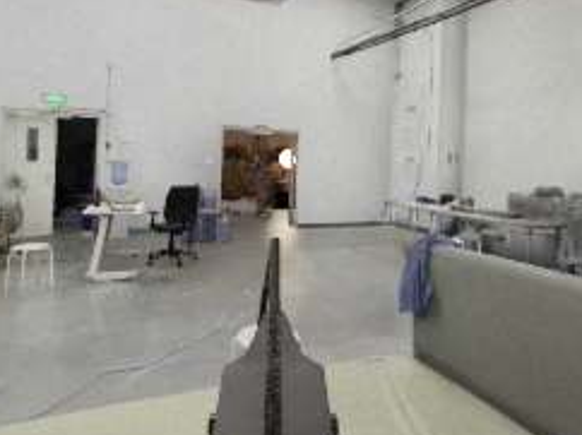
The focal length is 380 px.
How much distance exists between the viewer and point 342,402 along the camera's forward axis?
1.44 m

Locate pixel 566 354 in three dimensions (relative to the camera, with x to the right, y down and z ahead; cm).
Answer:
(78.7, 37.7, 119.4)

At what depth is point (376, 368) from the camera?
5.524ft

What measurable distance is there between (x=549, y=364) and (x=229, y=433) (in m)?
1.44

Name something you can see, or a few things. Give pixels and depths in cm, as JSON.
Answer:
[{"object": "blue garment", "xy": [419, 275], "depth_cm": 165.8}]

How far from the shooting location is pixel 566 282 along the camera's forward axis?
1193mm

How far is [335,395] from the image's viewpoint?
4.856 feet

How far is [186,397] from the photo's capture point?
141.3 centimetres

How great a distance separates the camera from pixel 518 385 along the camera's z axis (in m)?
1.34

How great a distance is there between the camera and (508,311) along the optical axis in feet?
4.41

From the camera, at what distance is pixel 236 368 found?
0.11 metres

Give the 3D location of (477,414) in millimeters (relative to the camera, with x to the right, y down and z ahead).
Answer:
(619, 641, 1415)
